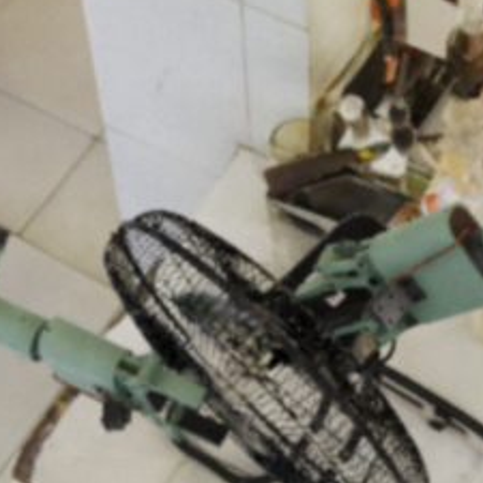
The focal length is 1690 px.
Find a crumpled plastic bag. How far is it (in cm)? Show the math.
Pixel: (477, 159)
Endpoints: (470, 120), (475, 207)
Apparent span = √((475 - 470)² + (207 - 120)²) = 87 px
True span ≈ 10.0 cm
Depth = focal length · true span / apparent span = 1690 · 10.0 / 87 = 194.3 cm
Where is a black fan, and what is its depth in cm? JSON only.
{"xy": [363, 355], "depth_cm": 171.1}
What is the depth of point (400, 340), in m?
2.022
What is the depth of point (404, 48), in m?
2.113
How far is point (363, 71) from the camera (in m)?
2.097
